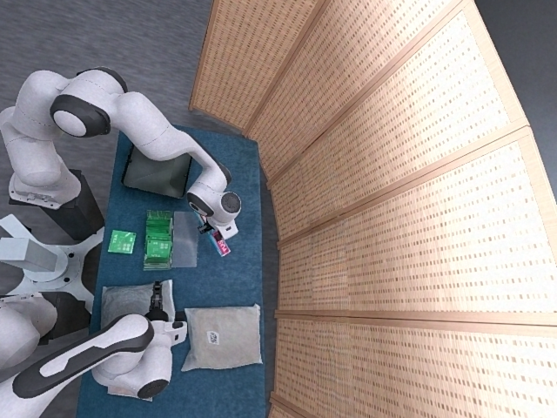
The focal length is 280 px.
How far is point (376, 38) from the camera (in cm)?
121.3
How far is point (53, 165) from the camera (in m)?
0.829
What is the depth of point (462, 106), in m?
0.939
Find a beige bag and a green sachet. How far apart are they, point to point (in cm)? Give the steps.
Beige bag: at (212, 340), depth ≈ 115.5 cm
Green sachet: at (121, 245), depth ≈ 115.6 cm
Difference in the image plane ≈ 54.6 cm
Depth difference = 115.6 − 115.5 = 0.1 cm
Total distance = √(difference in the image plane² + depth difference²) = √(54.6² + 0.1²) = 54.6 cm
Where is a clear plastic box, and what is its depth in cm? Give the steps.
Location: (184, 234)
Edge pixels: (170, 269), (172, 211)
Size in the image = √((172 − 170)² + (269 − 211)²) = 58 px
True size ≈ 24.6 cm
Depth = focal length × true size ÷ size in the image = 280 × 24.6 ÷ 58 = 118.8 cm
